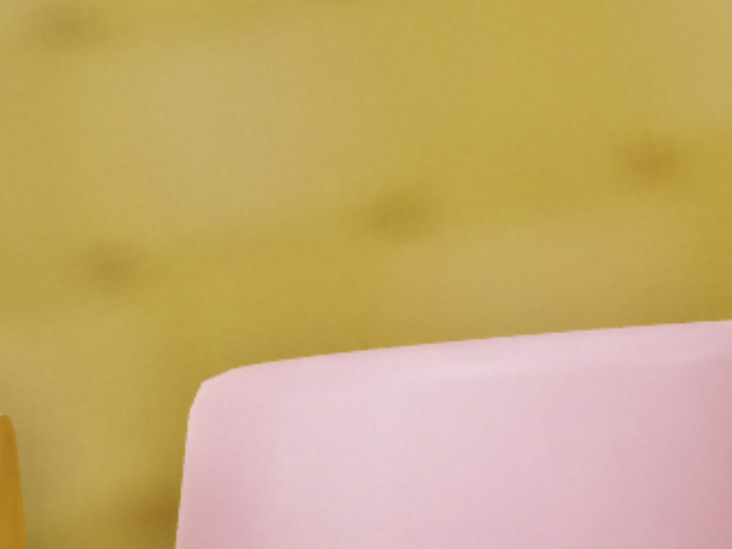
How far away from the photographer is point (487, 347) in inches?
4.85

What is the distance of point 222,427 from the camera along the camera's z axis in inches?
5.30

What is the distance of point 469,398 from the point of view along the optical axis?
0.401 ft

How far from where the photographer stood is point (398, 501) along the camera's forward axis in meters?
0.123

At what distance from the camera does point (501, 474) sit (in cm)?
12.1

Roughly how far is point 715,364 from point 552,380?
10 millimetres

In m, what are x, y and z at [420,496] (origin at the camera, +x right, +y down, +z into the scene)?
(0.003, 0.014, 0.123)

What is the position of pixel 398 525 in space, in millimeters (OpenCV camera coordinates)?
(2, 15, 123)

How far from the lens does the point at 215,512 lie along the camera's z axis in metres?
0.134

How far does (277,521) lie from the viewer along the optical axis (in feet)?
0.421

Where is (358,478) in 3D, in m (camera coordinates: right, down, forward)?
(0.000, 0.013, 0.125)

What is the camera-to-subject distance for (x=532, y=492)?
121 millimetres

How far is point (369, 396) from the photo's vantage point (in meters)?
0.125
